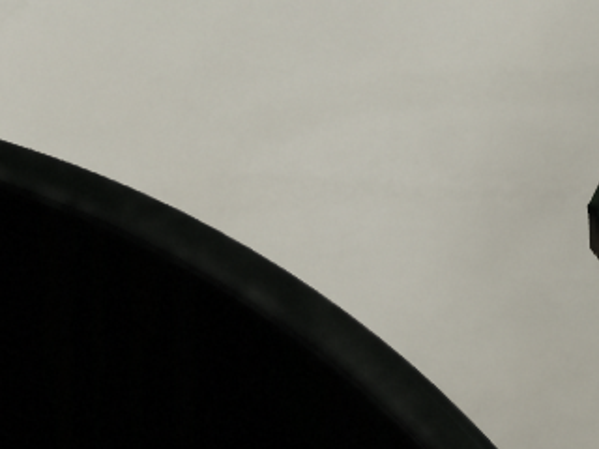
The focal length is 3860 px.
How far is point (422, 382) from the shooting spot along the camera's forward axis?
1.318ft

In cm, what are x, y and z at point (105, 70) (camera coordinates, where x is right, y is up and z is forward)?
(-4.2, 3.3, 83.3)

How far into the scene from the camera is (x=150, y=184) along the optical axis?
81.2 centimetres

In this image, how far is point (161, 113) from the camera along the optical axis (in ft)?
2.71

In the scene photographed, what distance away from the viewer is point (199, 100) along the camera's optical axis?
2.714 ft

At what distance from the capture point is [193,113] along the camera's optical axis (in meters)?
0.82

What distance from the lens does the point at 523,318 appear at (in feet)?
2.58

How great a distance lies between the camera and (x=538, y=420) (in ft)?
2.53

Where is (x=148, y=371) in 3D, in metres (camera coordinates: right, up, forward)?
(-0.017, -0.016, 0.430)

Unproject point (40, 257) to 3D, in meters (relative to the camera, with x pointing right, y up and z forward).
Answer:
(-0.029, -0.004, 0.427)

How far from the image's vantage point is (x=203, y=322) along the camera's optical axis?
1.371ft

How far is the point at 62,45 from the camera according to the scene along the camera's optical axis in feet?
2.75
